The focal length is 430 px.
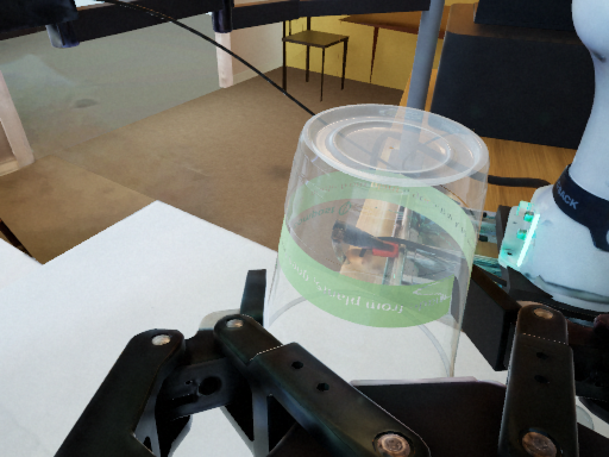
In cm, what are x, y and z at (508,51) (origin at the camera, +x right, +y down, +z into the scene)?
(43.9, -38.0, 93.5)

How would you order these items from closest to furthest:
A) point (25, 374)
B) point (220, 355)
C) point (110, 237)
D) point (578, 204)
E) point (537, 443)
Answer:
point (537, 443)
point (220, 355)
point (25, 374)
point (110, 237)
point (578, 204)

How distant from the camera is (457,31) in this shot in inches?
38.05

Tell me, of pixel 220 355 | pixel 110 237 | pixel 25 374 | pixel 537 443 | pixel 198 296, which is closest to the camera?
pixel 537 443

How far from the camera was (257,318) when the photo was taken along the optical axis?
0.412 ft

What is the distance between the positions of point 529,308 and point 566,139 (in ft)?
3.466

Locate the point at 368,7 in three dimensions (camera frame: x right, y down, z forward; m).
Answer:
(0.100, -0.348, 0.685)

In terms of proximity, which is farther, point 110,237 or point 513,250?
point 513,250

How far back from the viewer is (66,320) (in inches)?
10.62

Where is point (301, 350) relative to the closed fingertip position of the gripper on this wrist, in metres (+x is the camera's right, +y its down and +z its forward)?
(-0.022, 0.006, -0.076)

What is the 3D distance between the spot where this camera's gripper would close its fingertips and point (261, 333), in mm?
70

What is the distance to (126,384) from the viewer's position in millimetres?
93

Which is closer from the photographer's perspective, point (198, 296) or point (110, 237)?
point (198, 296)

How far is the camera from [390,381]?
0.099m

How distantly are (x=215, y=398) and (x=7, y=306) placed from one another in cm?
23.3

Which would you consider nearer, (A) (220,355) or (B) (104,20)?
(A) (220,355)

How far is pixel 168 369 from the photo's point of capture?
10.3 cm

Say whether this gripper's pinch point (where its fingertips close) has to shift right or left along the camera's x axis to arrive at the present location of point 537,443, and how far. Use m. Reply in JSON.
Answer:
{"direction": "right", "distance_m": 0.018}

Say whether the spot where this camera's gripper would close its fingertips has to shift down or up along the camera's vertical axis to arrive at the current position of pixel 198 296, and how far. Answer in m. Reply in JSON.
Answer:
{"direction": "down", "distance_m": 0.024}

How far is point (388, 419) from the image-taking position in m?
0.076

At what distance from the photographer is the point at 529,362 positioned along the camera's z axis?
9.2 cm

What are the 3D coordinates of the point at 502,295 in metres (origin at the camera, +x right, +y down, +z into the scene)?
(0.063, 0.021, 0.137)

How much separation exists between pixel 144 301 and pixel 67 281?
0.061 meters

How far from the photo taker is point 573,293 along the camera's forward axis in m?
0.517

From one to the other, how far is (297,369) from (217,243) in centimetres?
25.5

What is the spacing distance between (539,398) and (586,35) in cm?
40.7

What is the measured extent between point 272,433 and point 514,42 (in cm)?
103.9
